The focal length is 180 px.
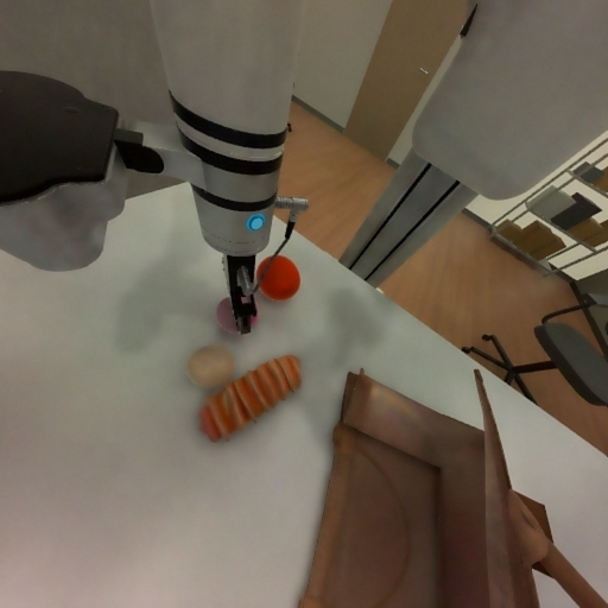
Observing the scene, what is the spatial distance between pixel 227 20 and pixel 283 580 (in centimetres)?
41.5

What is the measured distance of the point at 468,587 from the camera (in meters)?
0.225

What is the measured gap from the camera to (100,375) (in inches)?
9.25

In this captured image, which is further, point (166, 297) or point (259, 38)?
point (166, 297)

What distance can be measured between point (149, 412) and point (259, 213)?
280mm

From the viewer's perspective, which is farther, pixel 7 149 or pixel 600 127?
pixel 600 127

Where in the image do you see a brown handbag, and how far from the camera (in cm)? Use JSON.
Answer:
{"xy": [390, 496], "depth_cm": 25.8}

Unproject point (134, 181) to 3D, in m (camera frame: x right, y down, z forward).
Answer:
(-0.632, -0.459, 0.683)

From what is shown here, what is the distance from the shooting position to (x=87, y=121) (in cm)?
8.4

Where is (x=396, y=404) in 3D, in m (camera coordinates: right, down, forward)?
(0.152, 0.166, 0.302)

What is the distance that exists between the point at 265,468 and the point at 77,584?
0.173m

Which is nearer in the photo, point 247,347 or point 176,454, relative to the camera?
point 176,454

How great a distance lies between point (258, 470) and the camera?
0.769ft

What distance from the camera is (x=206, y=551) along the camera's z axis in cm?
19.2

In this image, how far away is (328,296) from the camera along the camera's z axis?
411mm

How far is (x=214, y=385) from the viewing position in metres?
0.241

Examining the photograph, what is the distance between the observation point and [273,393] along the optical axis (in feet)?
0.817

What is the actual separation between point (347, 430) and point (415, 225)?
54.6 centimetres
